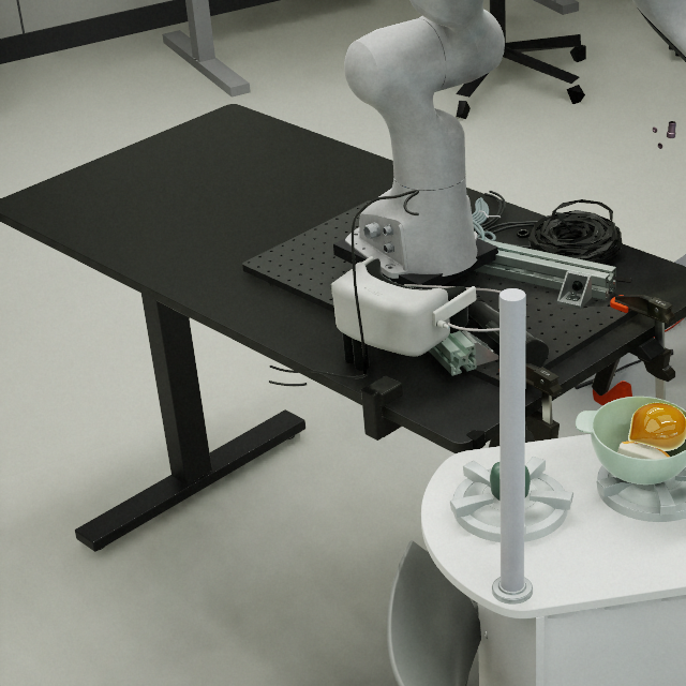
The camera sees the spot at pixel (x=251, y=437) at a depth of 355 centimetres.
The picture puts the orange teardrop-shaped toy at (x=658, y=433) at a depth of 183 centimetres.
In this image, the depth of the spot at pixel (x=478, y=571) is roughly 176 centimetres.
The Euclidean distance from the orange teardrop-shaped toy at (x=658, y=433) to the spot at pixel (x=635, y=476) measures 6 centimetres.
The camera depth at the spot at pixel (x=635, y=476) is 181 centimetres.
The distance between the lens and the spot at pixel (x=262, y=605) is 313 centimetres.
